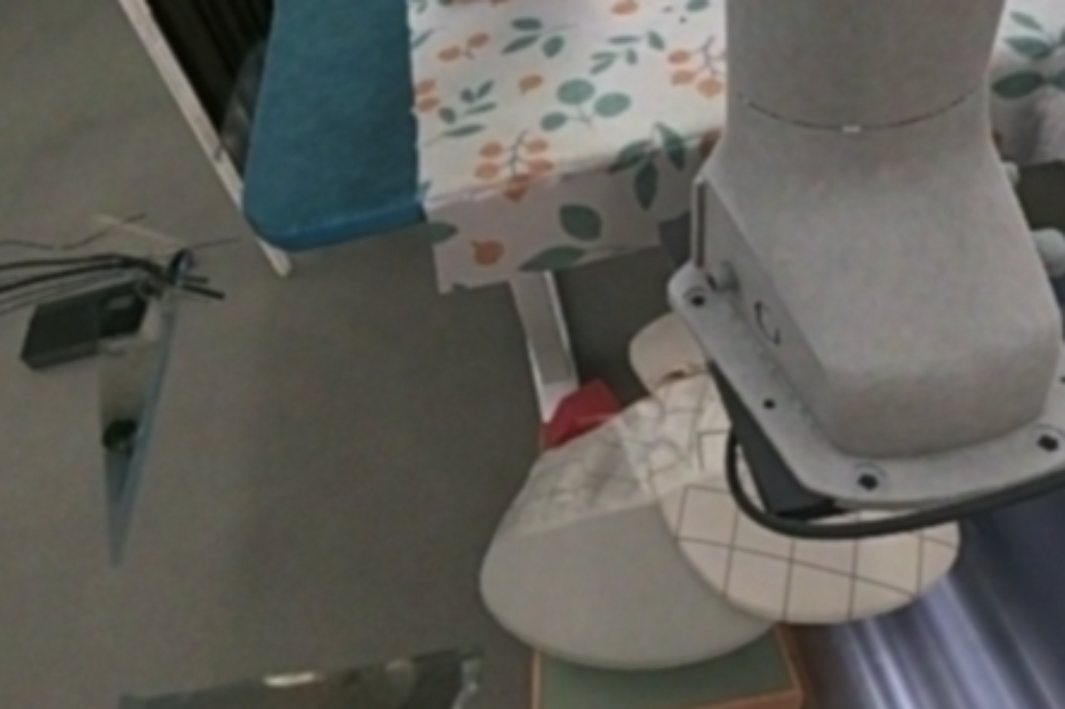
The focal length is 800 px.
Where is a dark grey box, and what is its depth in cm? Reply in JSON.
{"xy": [68, 344], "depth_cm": 164.1}
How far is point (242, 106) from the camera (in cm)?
148.1
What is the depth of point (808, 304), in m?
0.356
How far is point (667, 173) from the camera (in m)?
0.608
